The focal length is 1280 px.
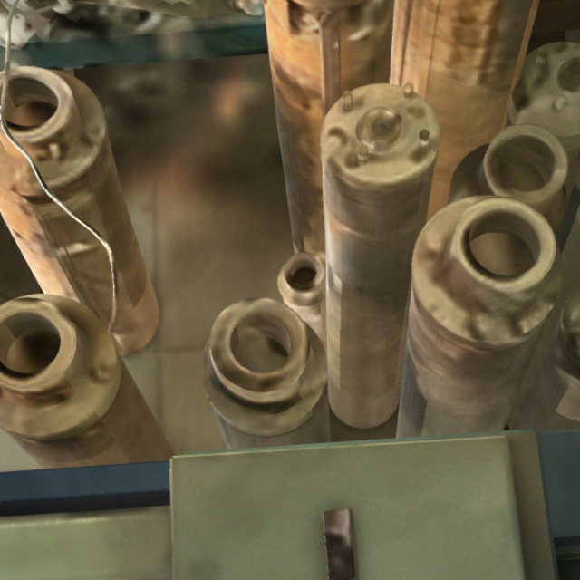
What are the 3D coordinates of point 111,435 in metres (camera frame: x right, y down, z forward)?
(-0.157, 0.128, 1.130)

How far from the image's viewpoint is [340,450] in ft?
2.35

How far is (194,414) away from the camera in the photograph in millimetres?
1645

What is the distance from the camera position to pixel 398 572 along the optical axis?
0.69 meters

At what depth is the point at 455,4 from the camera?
980mm

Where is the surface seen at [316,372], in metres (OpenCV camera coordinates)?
(0.023, 0.072, 1.120)

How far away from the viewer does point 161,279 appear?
1712mm

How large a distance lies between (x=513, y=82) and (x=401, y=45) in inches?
4.07

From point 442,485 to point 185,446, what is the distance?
0.95 m

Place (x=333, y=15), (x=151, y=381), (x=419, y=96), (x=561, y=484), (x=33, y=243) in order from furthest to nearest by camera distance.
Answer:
1. (x=151, y=381)
2. (x=33, y=243)
3. (x=333, y=15)
4. (x=419, y=96)
5. (x=561, y=484)

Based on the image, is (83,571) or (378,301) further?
(378,301)

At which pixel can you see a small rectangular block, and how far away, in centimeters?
(334,547), 68.8 centimeters

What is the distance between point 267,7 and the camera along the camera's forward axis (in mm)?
1145

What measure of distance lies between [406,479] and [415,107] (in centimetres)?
38.6

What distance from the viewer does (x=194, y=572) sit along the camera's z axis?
0.70 metres

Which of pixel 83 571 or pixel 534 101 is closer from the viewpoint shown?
pixel 83 571

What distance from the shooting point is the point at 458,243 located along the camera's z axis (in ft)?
3.06

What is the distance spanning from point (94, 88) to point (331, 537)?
1241mm
